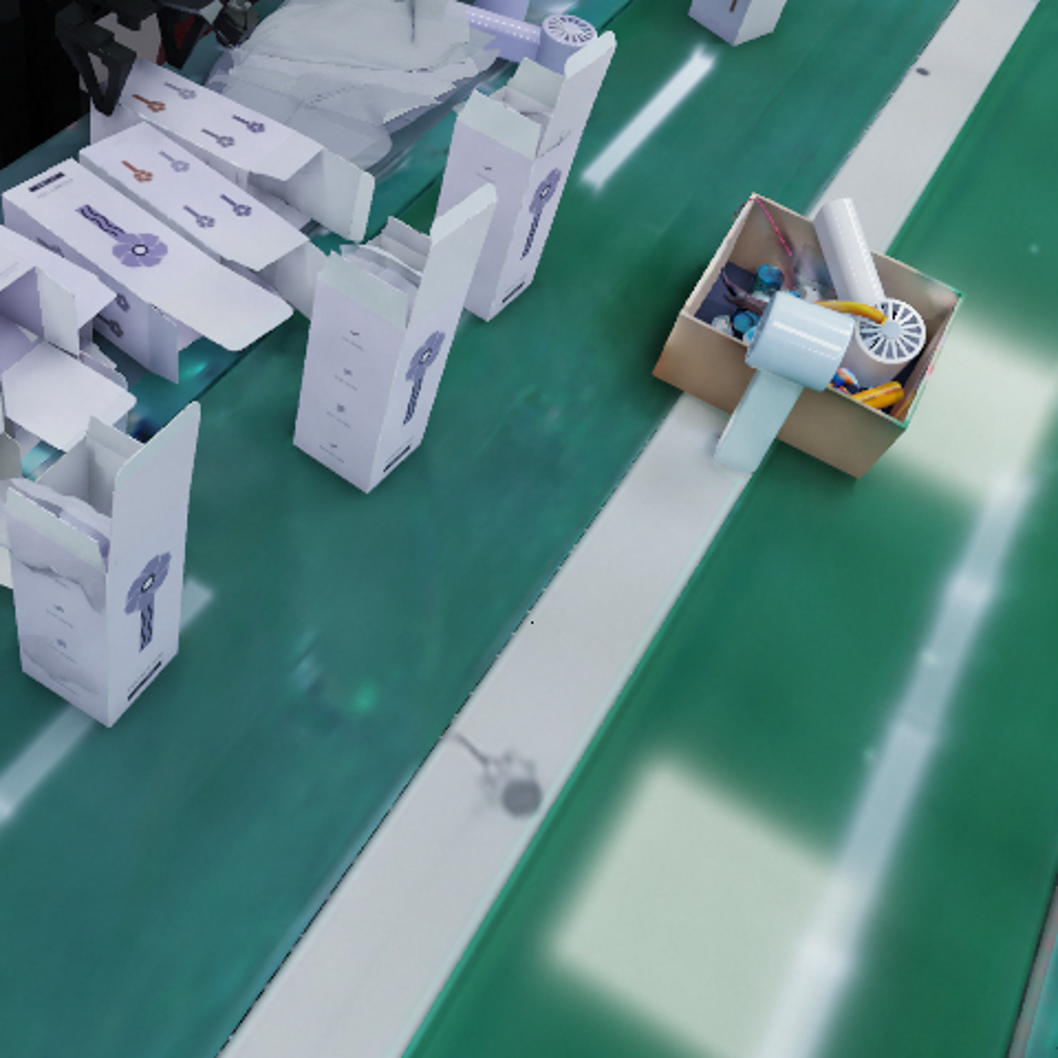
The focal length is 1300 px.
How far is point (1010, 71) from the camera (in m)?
1.497
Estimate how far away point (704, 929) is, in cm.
78.5
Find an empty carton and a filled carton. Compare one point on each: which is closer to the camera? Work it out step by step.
Empty carton: pixel (80, 212), depth ≈ 99.7 cm
Filled carton: pixel (146, 474), depth ≈ 65.5 cm
Depths: 65.5 < 99.7
Closer: filled carton
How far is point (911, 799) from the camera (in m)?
0.863
